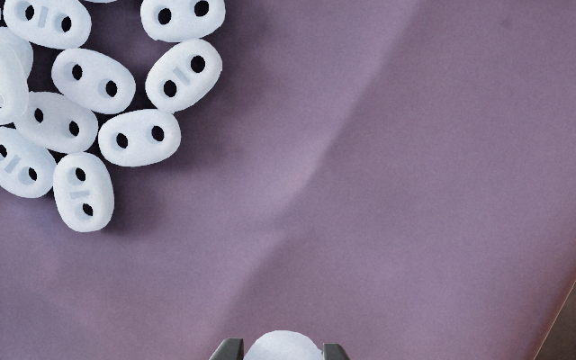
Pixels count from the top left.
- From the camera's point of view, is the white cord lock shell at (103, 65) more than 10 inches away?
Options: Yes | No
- No
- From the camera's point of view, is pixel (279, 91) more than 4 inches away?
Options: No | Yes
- Yes
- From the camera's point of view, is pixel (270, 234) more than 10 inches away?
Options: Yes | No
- No
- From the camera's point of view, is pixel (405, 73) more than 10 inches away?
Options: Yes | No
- No
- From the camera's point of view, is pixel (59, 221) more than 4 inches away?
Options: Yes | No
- Yes
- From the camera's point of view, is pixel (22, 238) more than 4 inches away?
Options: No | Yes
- Yes
